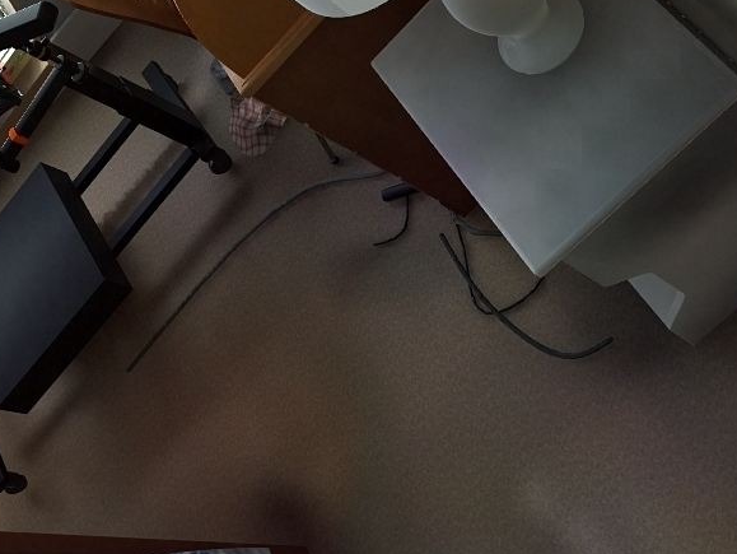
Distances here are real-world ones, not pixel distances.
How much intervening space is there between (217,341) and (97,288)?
0.311 metres

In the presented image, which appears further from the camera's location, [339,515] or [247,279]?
[247,279]

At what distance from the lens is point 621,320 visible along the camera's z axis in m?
1.945

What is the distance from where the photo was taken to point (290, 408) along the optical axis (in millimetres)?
2345

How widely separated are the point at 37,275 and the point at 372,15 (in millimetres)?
1347

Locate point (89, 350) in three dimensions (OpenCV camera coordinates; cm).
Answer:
(-74.9, 19.8, 278.0)

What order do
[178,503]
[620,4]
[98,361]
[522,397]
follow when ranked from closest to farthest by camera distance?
[620,4]
[522,397]
[178,503]
[98,361]

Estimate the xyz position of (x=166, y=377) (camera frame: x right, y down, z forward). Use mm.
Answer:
(-508, 252, 2593)

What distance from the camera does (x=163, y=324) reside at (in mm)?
2629

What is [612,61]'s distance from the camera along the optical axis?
1.340 m

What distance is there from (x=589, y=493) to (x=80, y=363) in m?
1.490

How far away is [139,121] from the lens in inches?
96.37

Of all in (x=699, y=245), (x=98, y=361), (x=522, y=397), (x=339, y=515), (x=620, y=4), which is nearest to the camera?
(x=620, y=4)

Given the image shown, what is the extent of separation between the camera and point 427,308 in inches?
86.63

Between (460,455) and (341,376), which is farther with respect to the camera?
(341,376)

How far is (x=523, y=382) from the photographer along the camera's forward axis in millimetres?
2030

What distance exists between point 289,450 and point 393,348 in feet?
1.127

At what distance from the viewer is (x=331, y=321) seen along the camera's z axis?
2338mm

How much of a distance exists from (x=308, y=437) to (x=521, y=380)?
1.743 ft

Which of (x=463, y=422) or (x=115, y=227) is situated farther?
(x=115, y=227)

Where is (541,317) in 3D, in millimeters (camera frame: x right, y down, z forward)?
(345, 81, 2042)

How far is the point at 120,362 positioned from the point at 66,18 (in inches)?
40.34

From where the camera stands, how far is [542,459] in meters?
1.968
